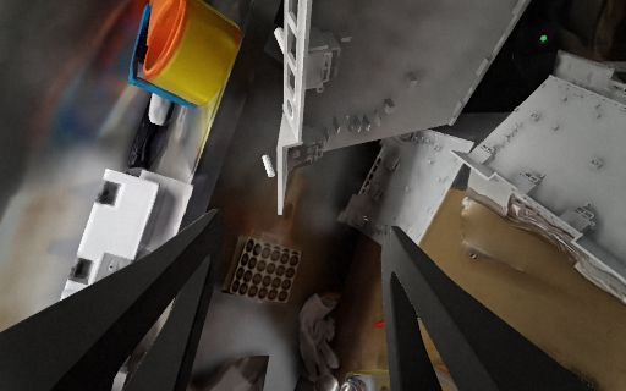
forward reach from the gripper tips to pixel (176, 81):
211 millimeters
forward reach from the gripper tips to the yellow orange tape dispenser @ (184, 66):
209 millimeters
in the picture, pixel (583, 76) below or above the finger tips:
Above
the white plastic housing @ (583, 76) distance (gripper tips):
443 millimeters
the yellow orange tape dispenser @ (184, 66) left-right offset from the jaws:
Left by 117 millimeters
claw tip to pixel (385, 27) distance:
113 millimeters
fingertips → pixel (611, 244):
360 millimeters
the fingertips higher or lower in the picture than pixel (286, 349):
Higher
